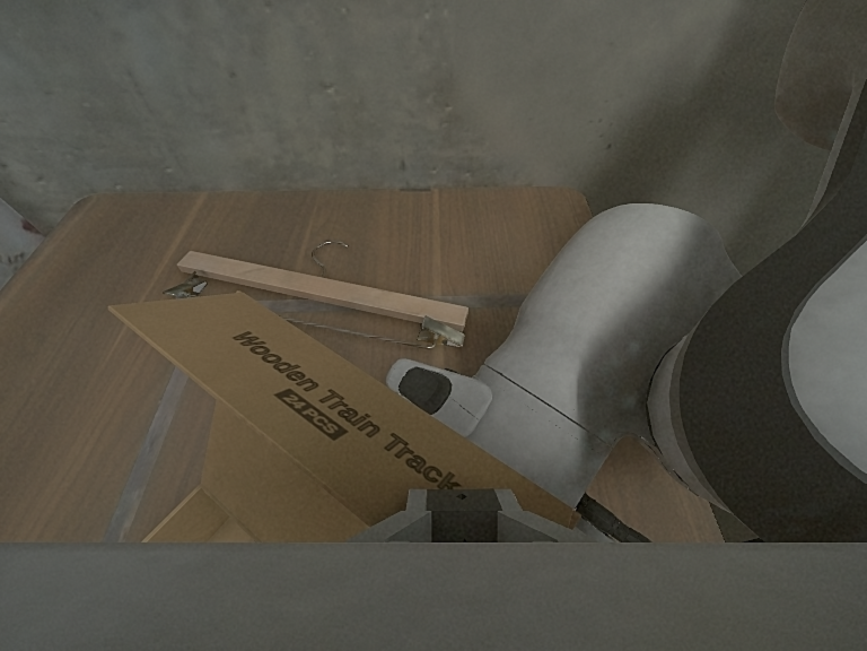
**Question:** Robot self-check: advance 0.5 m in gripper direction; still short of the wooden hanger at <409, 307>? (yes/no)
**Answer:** no

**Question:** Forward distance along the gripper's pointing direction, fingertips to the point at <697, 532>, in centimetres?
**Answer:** 19.8 cm

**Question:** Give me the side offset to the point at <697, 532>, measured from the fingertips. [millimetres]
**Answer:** right 201 mm

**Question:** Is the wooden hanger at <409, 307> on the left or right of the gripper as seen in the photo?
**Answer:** left

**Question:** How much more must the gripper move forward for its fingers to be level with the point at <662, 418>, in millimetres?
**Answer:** 60 mm

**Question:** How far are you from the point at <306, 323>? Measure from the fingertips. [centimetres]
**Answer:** 34.4 cm

